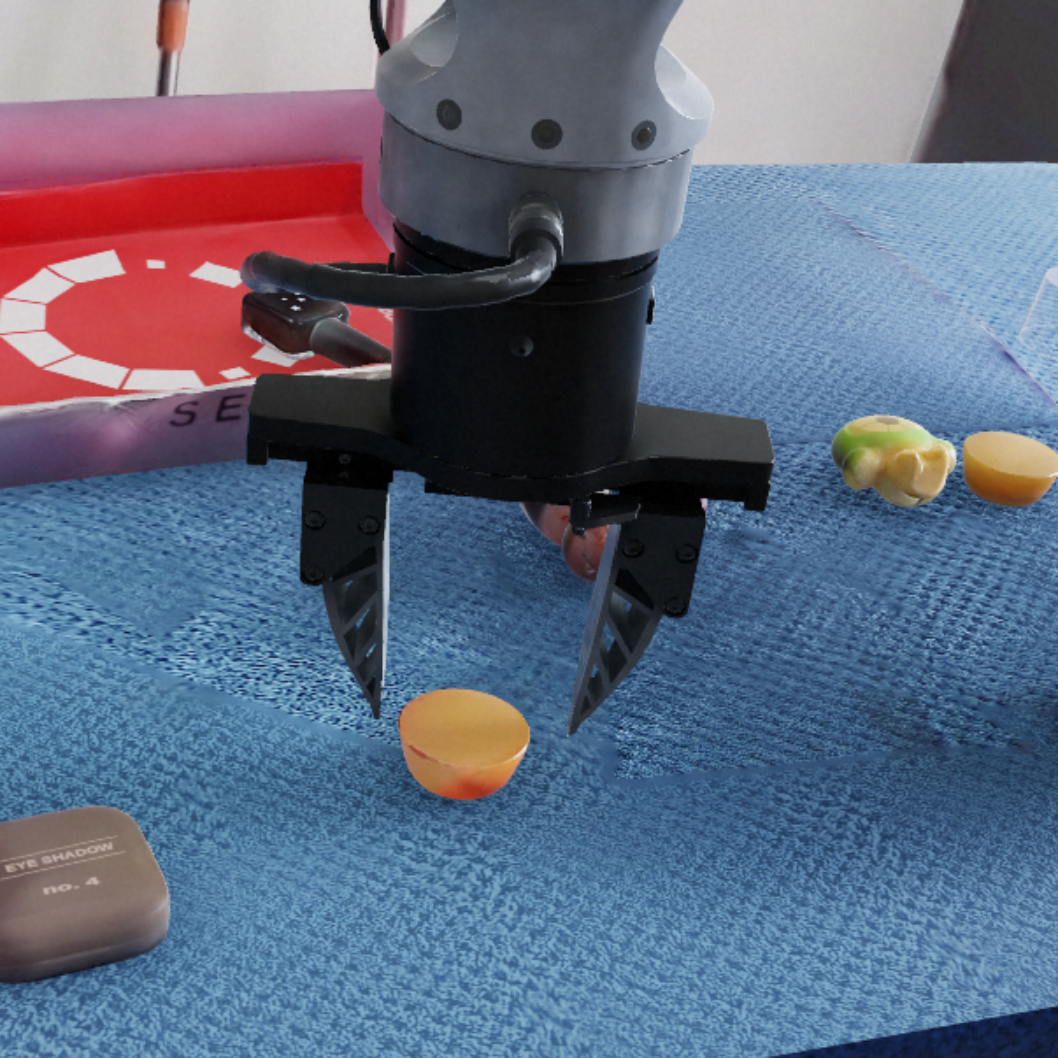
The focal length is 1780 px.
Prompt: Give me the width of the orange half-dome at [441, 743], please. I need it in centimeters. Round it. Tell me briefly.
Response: Around 4cm, I'd say.

